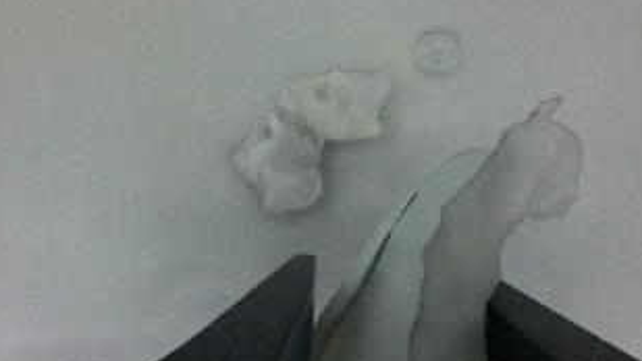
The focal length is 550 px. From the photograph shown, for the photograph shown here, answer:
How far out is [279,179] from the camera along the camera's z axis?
322mm

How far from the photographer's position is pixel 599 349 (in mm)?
69

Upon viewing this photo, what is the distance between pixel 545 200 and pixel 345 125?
9.14 inches

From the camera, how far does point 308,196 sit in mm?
329

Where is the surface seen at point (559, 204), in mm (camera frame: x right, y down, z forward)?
(46, 5, 105)

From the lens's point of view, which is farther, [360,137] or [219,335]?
[360,137]

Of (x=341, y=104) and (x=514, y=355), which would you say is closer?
(x=514, y=355)

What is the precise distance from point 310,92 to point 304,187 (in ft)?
0.187

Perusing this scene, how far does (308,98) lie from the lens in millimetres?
323

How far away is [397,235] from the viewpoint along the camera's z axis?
82 millimetres

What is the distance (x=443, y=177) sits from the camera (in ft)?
0.274

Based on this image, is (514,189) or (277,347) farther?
(514,189)

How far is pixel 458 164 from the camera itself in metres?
0.084

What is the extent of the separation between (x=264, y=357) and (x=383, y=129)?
0.271m

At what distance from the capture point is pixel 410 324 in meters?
0.074

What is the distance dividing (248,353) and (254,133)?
0.290m

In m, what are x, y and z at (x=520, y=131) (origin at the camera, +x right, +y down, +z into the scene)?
(0.031, -0.008, 0.086)
